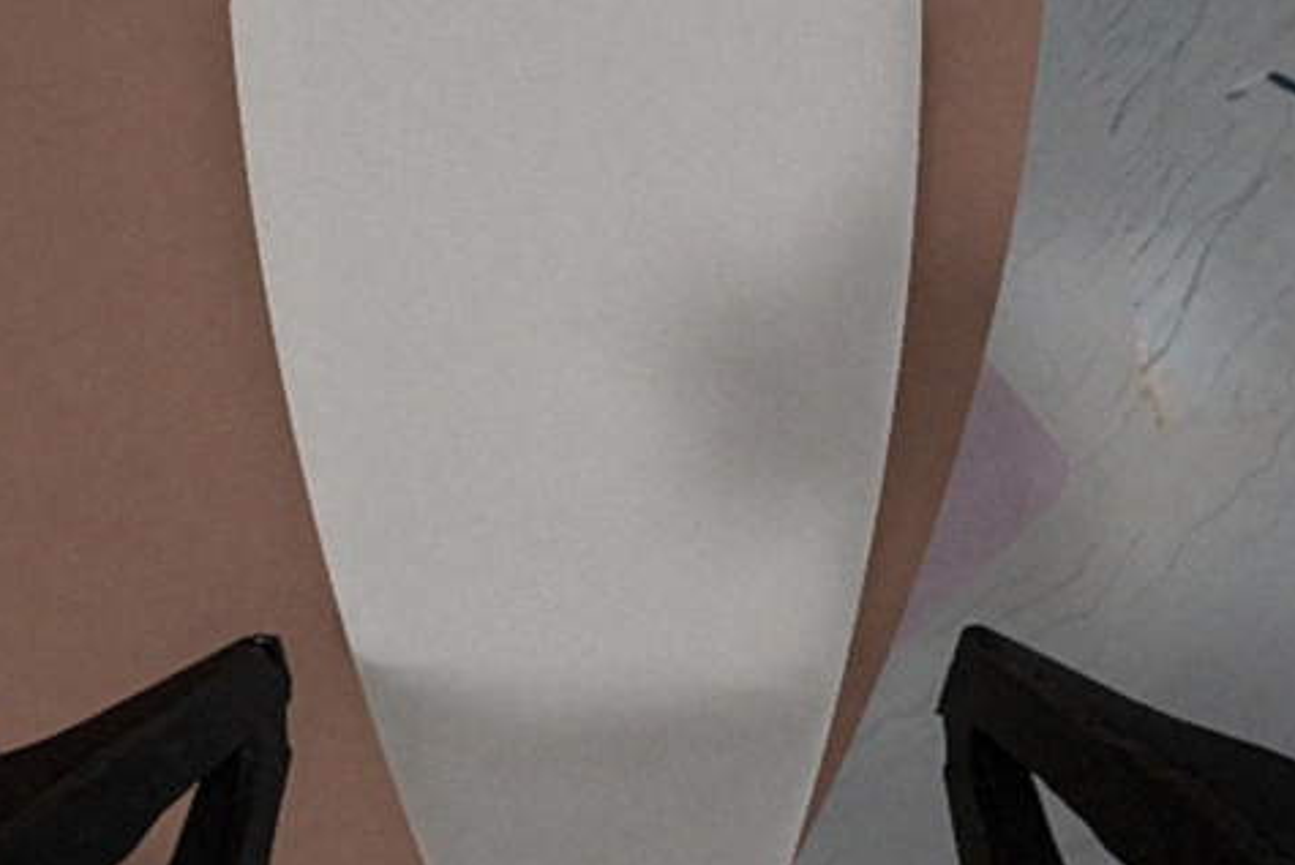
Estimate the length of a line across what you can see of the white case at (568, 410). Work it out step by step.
Physical span: about 6.4 cm
Edge pixels: (294, 431), (896, 385)
Apparent span = sqrt((896 - 294)^2 + (431 - 385)^2) = 604 px
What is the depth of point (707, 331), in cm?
7.3
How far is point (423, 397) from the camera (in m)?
0.074
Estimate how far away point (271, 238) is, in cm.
6.9
